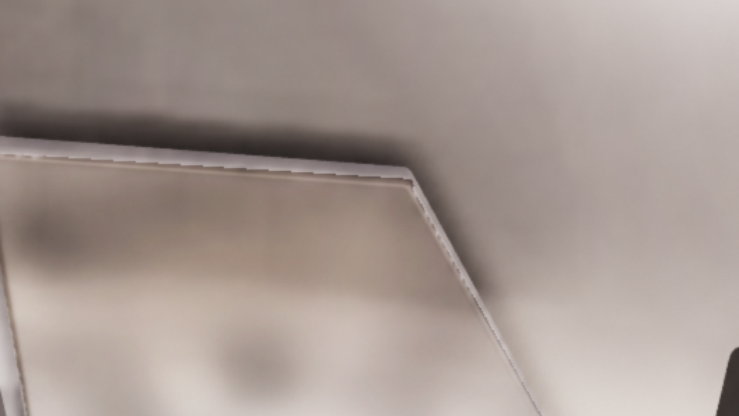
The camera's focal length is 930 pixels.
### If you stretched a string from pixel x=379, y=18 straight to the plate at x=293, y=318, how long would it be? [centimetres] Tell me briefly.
A straight line from pixel x=379, y=18 to the plate at x=293, y=318 would be 3.6 centimeters long.

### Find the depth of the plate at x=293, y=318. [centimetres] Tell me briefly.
Relative to the camera, the plate at x=293, y=318 sits at a depth of 10.9 centimeters.

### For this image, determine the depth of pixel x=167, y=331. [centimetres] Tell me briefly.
Pixel x=167, y=331 has a depth from the camera of 10.8 centimeters.

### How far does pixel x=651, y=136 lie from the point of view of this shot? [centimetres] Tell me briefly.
The z-distance from the camera to pixel x=651, y=136 is 10.8 centimeters.

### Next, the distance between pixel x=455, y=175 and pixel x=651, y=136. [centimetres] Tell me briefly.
The vector from pixel x=455, y=175 to pixel x=651, y=136 has a length of 2.3 centimeters.

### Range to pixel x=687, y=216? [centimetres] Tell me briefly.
In camera coordinates, pixel x=687, y=216 has a depth of 11.3 centimeters.

